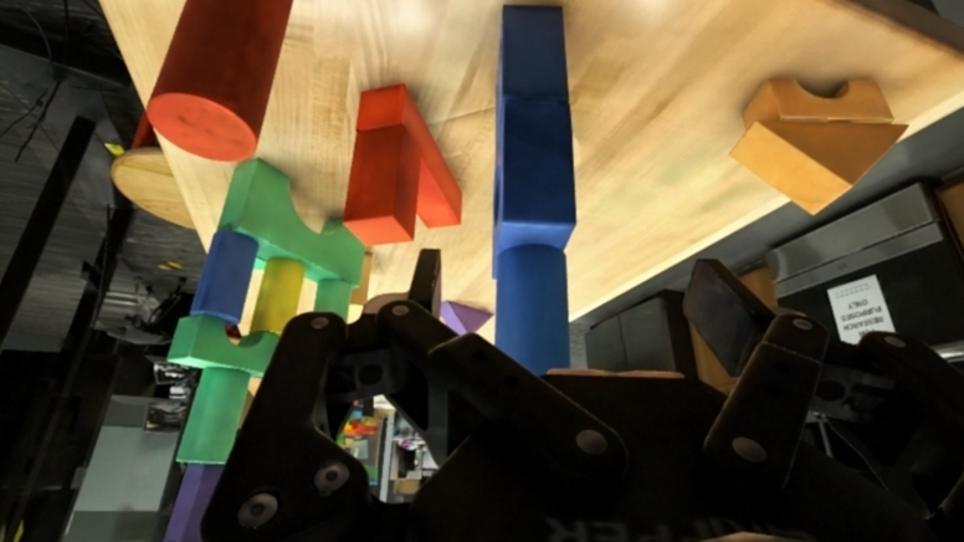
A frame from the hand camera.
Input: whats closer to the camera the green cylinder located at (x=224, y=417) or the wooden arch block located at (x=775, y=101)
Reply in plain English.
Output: The wooden arch block is the nearer one.
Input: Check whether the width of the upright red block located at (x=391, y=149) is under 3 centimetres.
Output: no
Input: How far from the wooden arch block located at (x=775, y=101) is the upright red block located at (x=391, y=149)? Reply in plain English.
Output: They're about 27 centimetres apart.
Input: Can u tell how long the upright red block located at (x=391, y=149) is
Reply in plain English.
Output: I make the upright red block located at (x=391, y=149) about 8 centimetres.
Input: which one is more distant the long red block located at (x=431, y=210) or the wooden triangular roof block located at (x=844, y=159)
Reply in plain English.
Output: It's the long red block.
